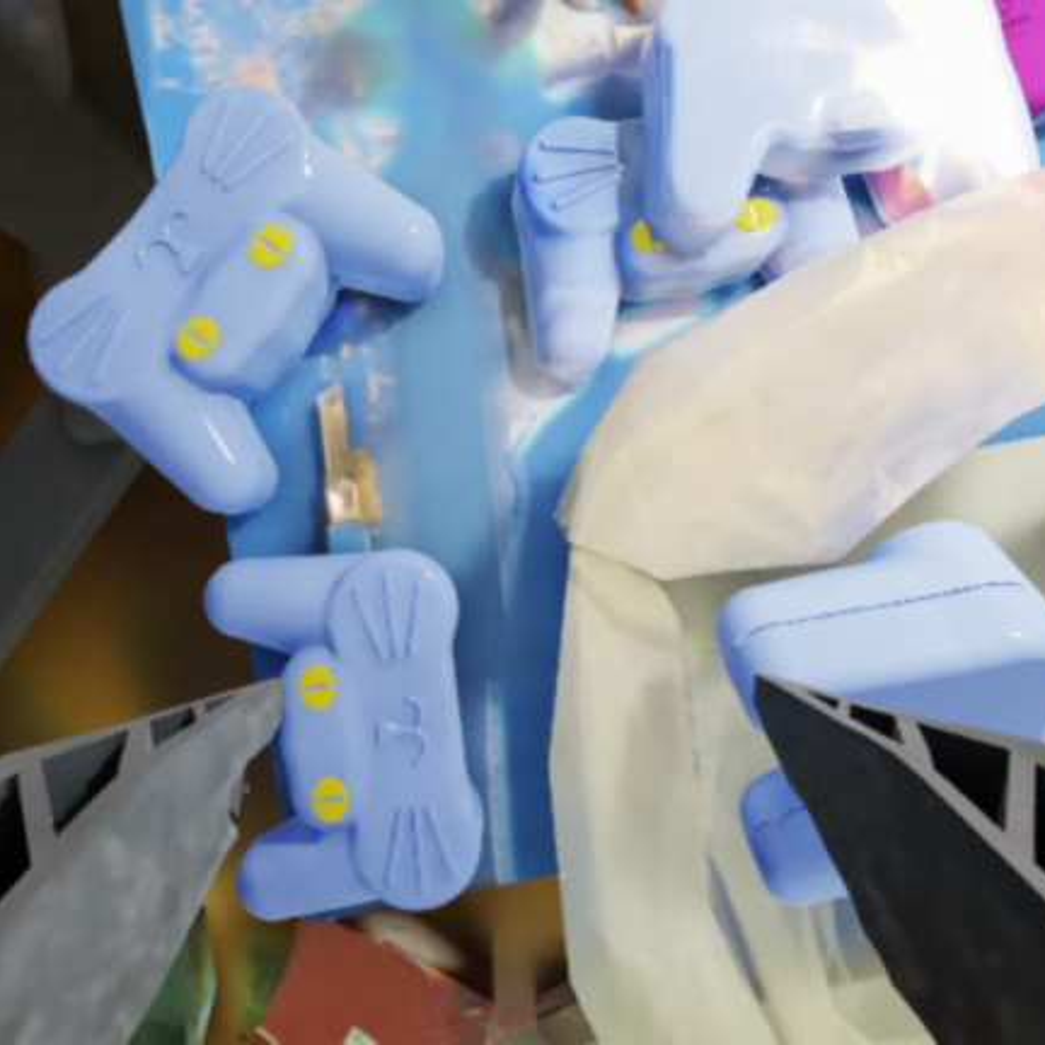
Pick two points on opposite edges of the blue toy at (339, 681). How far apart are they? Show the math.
True span ≈ 11.5 cm
Opposite edges: (325, 556), (365, 902)
Apparent span = √((365 − 325)² + (902 − 556)²) = 348 px
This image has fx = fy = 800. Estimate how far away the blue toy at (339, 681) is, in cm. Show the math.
Depth = focal length × true span ÷ apparent span = 800 × 11.5 ÷ 348 = 26.4 cm
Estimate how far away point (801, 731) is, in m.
0.100
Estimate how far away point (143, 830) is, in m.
0.076
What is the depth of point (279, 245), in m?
0.248
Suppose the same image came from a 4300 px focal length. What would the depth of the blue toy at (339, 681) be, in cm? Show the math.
Depth = focal length × true span ÷ apparent span = 4300 × 11.5 ÷ 348 = 142.1 cm
